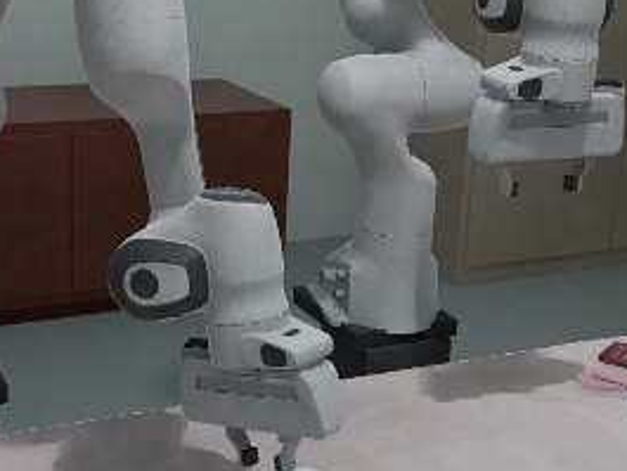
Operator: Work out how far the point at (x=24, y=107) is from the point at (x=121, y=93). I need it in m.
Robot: 1.96 m
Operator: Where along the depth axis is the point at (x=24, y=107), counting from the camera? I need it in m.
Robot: 3.15 m
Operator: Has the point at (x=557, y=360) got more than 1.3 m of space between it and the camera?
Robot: Yes
